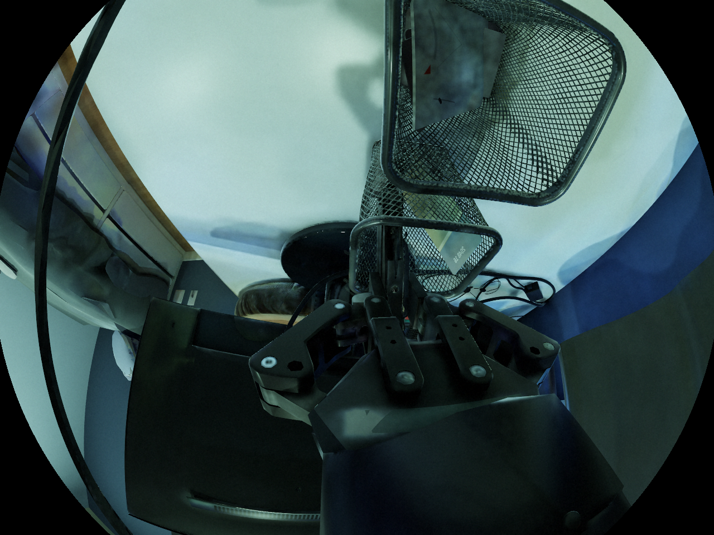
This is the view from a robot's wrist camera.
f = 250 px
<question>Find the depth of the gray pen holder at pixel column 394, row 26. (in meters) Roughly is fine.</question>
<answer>About 0.05 meters.</answer>
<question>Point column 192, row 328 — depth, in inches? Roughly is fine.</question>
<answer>Approximately 11 inches.</answer>
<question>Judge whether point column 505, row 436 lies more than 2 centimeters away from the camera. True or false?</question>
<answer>true</answer>
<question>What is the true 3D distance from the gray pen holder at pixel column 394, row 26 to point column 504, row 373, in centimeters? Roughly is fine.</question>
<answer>It's about 12 centimeters.</answer>
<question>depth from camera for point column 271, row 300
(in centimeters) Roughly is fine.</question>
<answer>I'd say 41 centimeters.</answer>
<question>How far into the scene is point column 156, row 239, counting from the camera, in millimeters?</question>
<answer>Roughly 1377 millimeters from the viewpoint.</answer>
